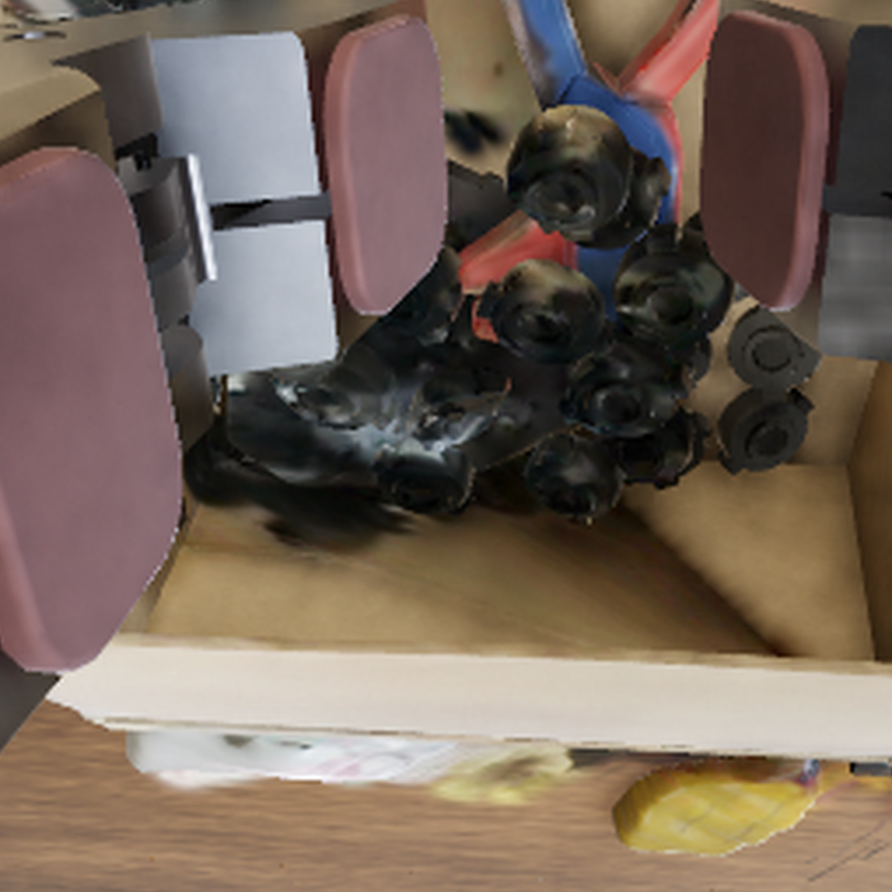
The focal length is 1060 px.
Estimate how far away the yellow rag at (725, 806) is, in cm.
70.3
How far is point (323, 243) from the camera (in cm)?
10.6
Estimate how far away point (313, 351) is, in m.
0.11
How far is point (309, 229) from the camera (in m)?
0.10
